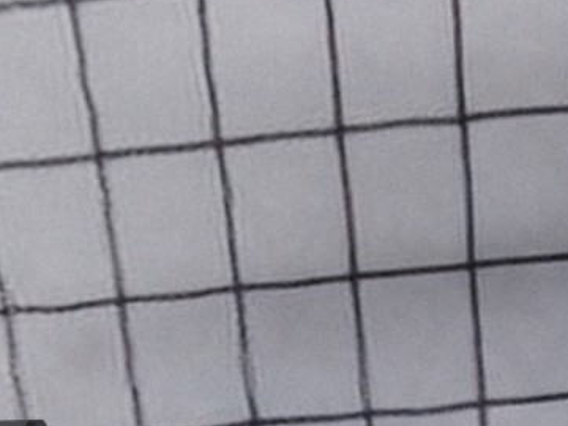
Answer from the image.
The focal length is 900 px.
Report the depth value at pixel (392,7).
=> 11.2in.
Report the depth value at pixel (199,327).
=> 11.8in.
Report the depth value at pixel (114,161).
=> 11.4in.
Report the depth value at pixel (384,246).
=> 11.7in.
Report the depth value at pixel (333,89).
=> 11.3in.
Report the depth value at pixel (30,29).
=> 11.1in.
